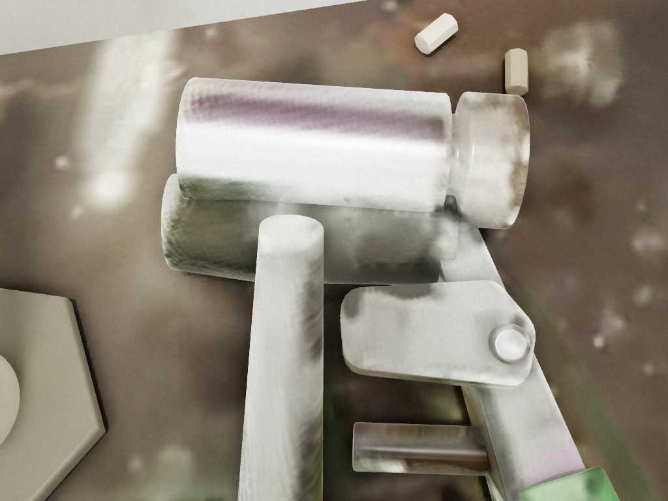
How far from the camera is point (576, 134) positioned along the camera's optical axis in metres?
0.15

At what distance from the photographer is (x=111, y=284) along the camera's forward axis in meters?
0.14

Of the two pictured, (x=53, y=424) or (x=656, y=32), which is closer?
(x=53, y=424)

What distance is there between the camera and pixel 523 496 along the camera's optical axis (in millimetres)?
103

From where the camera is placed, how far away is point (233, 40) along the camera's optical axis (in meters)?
0.16

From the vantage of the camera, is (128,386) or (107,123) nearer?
(128,386)

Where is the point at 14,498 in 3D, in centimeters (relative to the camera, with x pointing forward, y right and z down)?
(11.4, -5.4, 4.2)

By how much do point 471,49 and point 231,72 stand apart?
57mm

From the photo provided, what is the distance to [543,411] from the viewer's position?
10.8cm

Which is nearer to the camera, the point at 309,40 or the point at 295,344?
the point at 295,344

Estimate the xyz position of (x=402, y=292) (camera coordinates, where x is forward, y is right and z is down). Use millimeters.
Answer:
(112, 11, 7)

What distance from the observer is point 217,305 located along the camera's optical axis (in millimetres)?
134

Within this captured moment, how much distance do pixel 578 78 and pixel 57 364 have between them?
128mm

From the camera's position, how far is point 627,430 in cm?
12.5

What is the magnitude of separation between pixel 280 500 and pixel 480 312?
0.04 meters

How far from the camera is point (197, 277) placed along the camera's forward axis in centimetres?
13.7

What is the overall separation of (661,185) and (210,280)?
0.10m
